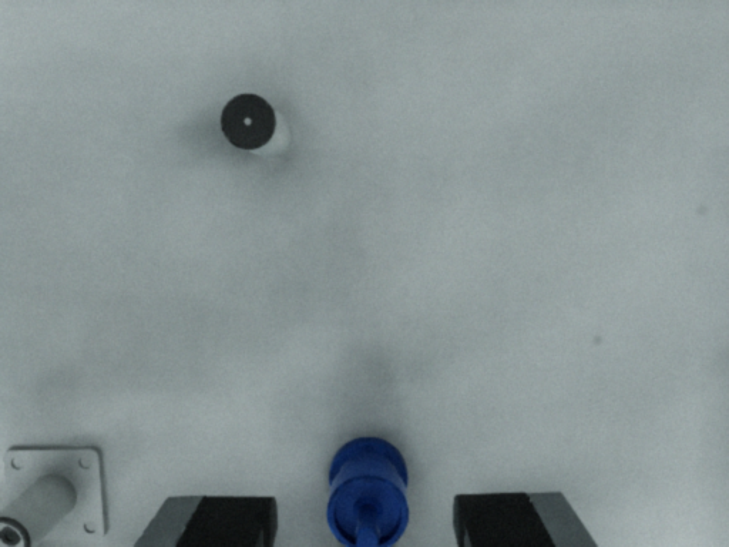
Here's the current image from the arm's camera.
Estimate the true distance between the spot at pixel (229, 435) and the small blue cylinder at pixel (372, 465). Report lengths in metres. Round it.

0.03

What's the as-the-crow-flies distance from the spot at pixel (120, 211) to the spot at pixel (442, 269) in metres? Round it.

0.06

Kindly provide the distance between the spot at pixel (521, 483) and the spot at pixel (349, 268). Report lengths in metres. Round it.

0.05

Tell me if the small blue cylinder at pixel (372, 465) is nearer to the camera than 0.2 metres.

yes

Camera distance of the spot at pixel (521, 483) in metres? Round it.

0.11

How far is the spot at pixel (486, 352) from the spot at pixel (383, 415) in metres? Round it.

0.02

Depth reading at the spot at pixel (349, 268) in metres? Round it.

0.11

